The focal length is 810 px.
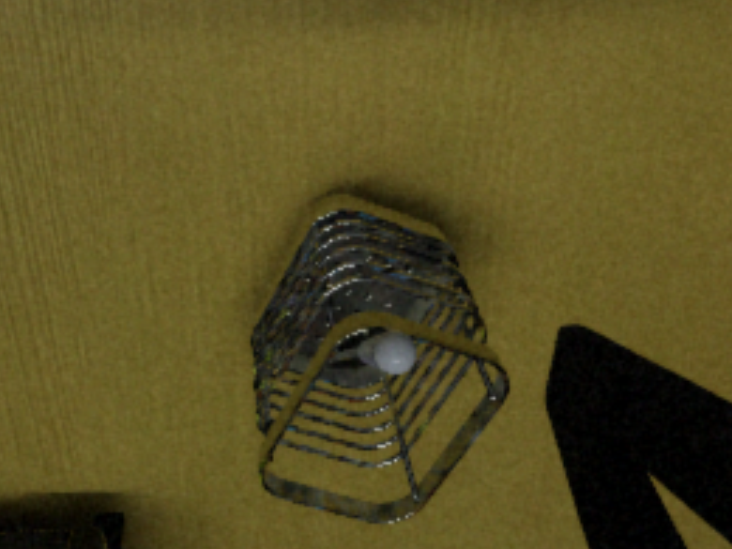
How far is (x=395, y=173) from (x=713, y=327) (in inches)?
8.15

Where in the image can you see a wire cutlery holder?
[347, 302]

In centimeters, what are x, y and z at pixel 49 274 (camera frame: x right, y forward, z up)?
(-16.2, 39.8, 0.1)

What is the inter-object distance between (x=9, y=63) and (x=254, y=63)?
10.8cm

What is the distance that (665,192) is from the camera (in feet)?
1.40

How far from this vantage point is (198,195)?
38.4 centimetres

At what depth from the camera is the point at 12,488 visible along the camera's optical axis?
1.597 feet

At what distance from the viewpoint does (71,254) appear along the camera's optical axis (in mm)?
393

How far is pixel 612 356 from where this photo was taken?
105 millimetres

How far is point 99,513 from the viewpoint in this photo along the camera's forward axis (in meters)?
0.51

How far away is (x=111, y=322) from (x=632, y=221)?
10.63 inches

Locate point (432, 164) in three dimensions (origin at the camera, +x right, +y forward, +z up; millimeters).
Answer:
(29, 395, 55)

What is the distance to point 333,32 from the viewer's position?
345 mm

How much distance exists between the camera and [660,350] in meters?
0.49
